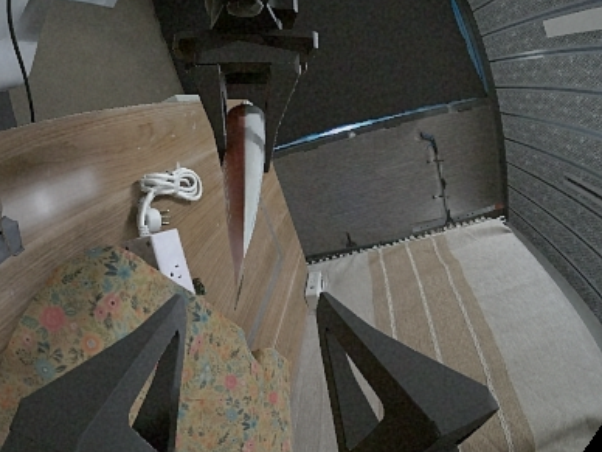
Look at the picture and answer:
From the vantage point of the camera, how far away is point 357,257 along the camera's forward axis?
1114mm

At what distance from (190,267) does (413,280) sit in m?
0.746

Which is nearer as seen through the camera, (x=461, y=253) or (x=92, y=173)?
(x=92, y=173)

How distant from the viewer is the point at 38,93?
0.706 m

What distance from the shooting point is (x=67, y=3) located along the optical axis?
770mm

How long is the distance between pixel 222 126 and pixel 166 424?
17.1 cm

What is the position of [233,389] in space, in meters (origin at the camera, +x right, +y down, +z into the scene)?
(-0.081, 0.214, 0.309)

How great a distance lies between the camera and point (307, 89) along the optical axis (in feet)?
5.921

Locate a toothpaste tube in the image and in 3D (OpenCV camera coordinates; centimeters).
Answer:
(247, 191), at (-2.9, -1.9, 14.6)

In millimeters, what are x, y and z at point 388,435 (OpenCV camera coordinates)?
(23, 50, 51)

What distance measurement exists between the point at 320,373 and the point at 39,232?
0.717m

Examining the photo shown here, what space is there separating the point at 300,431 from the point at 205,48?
723 mm

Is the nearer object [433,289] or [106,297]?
[106,297]

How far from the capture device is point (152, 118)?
1.163 ft

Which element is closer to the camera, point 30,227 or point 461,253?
point 30,227

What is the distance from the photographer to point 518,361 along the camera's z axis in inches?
18.59

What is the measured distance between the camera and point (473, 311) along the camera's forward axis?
67.1 cm

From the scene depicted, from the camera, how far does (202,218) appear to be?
445 millimetres
